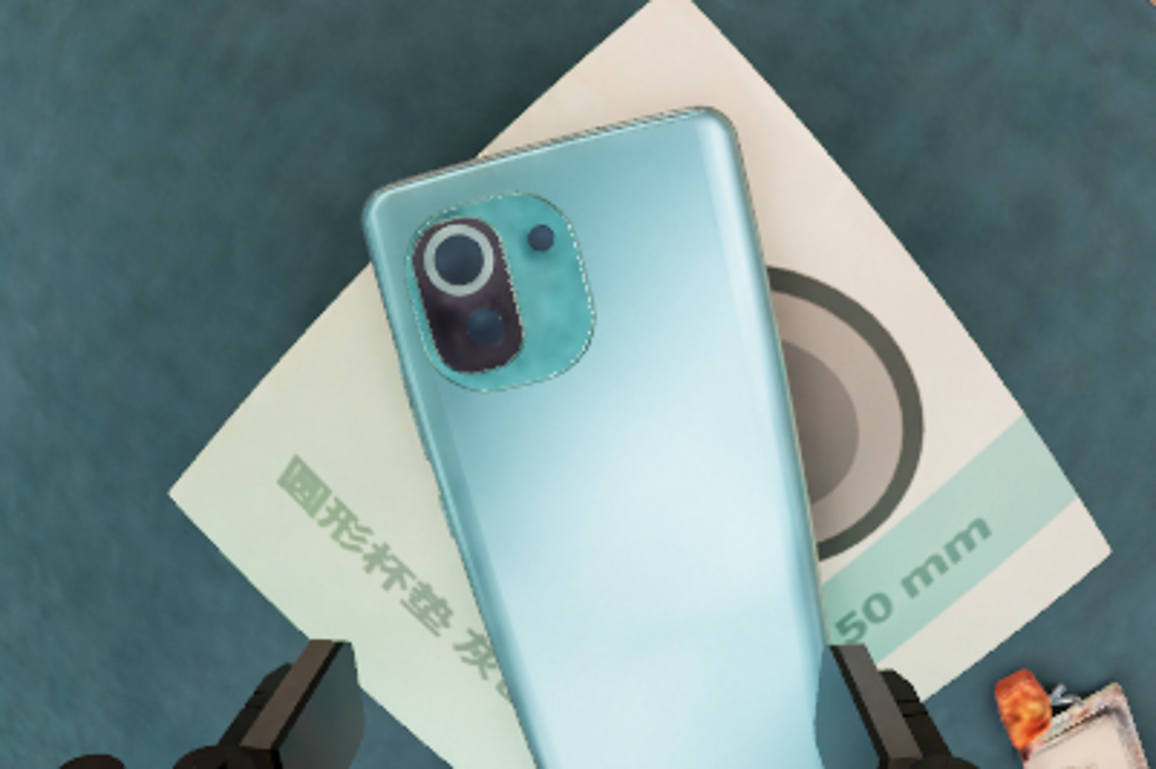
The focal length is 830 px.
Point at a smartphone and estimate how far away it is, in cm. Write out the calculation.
Pixel: (661, 479)
Opposite edges: (446, 524), (798, 446)
Apparent size = √((798 − 446)² + (524 − 446)²) = 361 px
Physical size ≈ 7.3 cm
Depth = focal length × physical size ÷ apparent size = 830 × 7.3 ÷ 361 = 16.8 cm
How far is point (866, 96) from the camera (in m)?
0.239
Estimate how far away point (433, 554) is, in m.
0.181
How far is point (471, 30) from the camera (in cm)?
23.7
